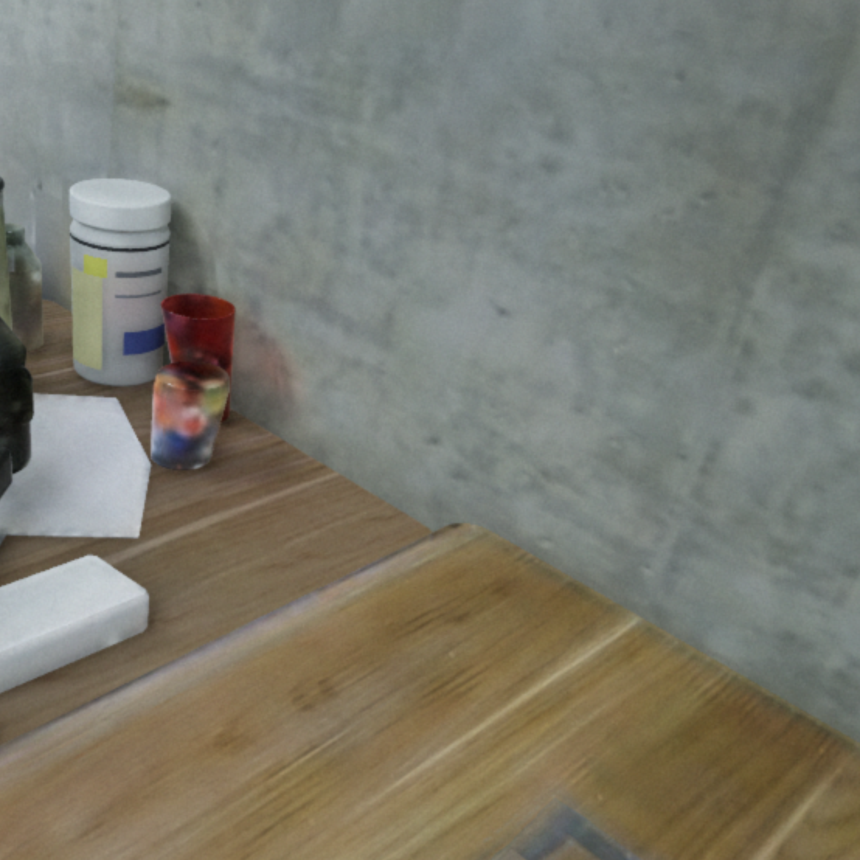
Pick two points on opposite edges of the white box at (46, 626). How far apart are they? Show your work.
True span ≈ 7.4 cm
Edges: (25, 577), (62, 665)
Span in the image = √((62 - 25)² + (665 - 577)²) = 95 px
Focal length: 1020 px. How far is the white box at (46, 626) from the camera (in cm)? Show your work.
Depth = focal length · true span / span in the image = 1020 · 7.4 / 95 = 79.5 cm
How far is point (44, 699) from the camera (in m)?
0.708
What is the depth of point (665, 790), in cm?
64.6
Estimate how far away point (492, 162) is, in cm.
82.7
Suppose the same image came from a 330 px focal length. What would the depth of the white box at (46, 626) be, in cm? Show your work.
Depth = focal length · true span / span in the image = 330 · 7.4 / 95 = 25.7 cm
